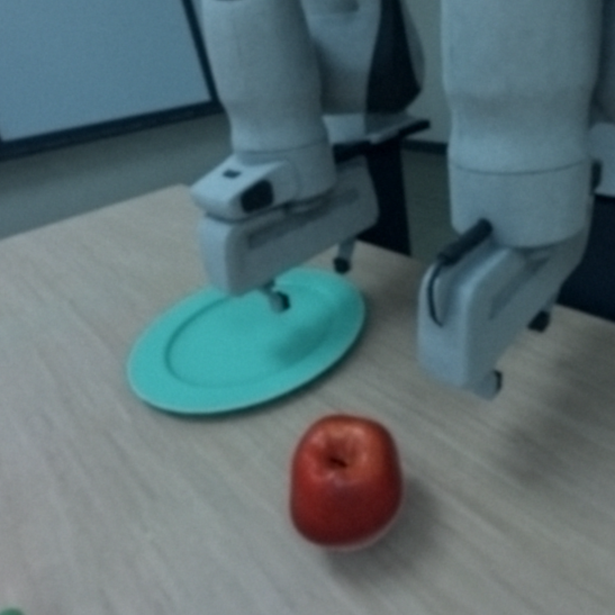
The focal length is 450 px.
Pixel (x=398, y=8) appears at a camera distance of 37.0 cm.
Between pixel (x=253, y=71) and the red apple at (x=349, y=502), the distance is 31.3 cm.
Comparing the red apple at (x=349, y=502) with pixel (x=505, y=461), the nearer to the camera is the red apple at (x=349, y=502).
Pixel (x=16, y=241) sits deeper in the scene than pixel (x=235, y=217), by 57.2 cm.
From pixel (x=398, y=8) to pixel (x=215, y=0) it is 15.7 cm.
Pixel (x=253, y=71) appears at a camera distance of 35.1 cm.
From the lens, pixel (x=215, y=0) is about 33.9 cm away.
